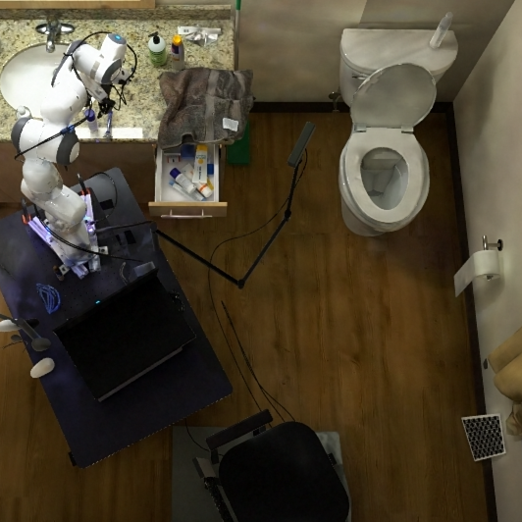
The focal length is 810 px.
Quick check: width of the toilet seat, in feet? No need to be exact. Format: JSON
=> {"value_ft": 1}
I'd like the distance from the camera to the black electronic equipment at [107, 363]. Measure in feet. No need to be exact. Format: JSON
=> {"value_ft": 9}
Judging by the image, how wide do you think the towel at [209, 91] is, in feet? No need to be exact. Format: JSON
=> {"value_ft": 1}
